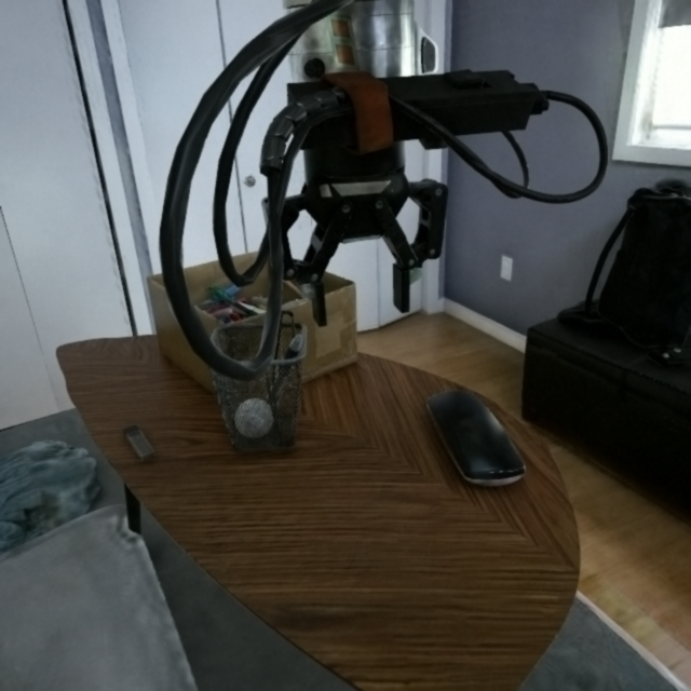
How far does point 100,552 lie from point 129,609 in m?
0.151

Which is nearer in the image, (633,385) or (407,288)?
(407,288)

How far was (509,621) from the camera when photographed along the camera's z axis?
410mm

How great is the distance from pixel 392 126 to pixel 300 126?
6.9cm

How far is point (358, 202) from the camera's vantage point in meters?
0.426

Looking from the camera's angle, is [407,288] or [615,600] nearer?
[407,288]

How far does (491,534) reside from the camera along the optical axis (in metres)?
0.488

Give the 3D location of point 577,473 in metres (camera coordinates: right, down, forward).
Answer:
(0.833, 0.460, 2.054)

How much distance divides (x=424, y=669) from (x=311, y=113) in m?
0.351

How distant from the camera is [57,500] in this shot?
1234 millimetres

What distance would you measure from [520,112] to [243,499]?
40.0 cm

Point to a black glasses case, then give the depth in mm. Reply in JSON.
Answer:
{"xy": [486, 446], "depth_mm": 561}

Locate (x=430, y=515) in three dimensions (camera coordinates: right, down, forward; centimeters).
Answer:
(7.6, 15.2, 51.2)

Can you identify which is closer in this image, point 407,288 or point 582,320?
point 407,288

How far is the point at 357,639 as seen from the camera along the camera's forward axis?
400 millimetres

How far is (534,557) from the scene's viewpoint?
464 millimetres

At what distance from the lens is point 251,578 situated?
45.2 cm

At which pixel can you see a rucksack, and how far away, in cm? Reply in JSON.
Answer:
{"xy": [642, 261], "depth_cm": 186.1}

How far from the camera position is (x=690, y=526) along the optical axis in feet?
5.877
